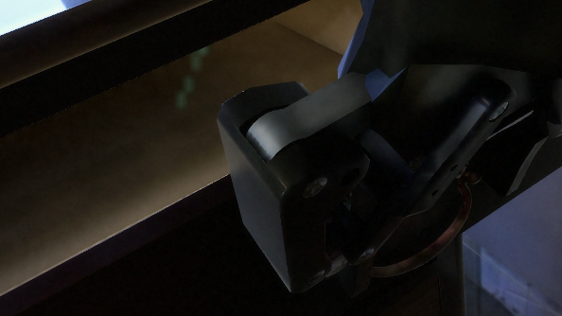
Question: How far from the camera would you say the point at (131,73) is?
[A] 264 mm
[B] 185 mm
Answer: [A] 264 mm

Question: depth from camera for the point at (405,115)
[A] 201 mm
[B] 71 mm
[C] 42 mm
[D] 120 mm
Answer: [D] 120 mm

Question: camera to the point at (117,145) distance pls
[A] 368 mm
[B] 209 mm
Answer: [A] 368 mm

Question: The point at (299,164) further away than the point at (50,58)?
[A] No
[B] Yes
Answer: [A] No

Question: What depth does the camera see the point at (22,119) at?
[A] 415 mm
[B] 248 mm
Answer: [B] 248 mm

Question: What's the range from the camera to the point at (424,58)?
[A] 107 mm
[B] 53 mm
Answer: [A] 107 mm

